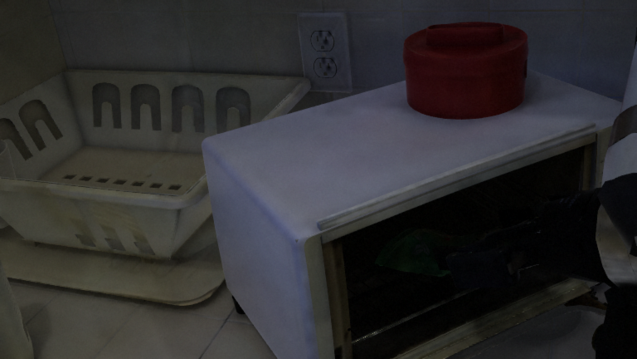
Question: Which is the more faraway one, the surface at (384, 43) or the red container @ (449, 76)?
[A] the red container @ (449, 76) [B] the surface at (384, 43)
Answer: [B] the surface at (384, 43)

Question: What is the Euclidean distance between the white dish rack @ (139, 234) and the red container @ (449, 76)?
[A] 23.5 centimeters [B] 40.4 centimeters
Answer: [B] 40.4 centimeters

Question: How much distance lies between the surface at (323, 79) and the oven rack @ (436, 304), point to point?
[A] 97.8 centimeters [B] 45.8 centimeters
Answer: [B] 45.8 centimeters

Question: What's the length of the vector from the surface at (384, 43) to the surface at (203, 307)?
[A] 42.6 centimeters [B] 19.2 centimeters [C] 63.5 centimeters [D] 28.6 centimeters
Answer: [A] 42.6 centimeters

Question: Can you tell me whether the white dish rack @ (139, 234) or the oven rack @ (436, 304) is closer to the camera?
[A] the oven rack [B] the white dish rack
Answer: [A] the oven rack

